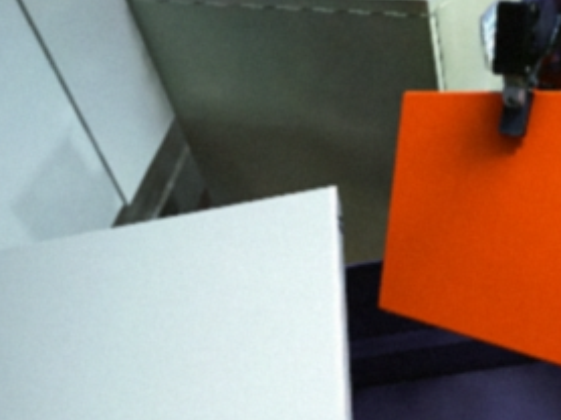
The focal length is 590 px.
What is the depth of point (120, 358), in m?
0.513
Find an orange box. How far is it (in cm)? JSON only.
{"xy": [555, 206], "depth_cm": 46.3}
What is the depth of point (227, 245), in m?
0.605
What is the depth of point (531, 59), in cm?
48.3
